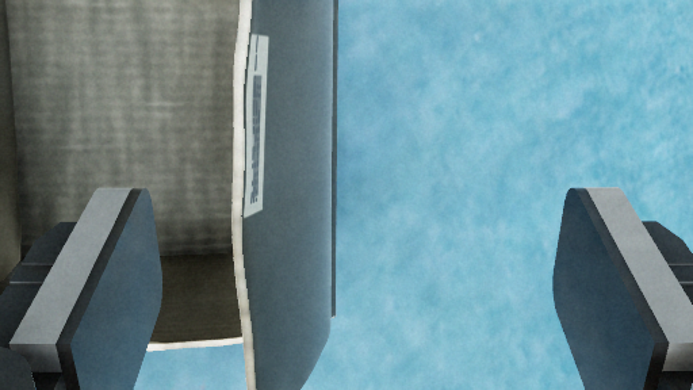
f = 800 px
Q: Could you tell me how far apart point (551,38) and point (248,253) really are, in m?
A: 0.220 m.
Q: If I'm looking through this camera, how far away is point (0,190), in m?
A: 0.256 m.
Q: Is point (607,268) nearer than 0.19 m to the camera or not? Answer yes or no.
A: Yes.
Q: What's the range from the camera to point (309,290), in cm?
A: 18.3 cm.
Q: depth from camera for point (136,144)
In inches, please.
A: 11.6 in.
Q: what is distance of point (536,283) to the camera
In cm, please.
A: 34.1 cm.
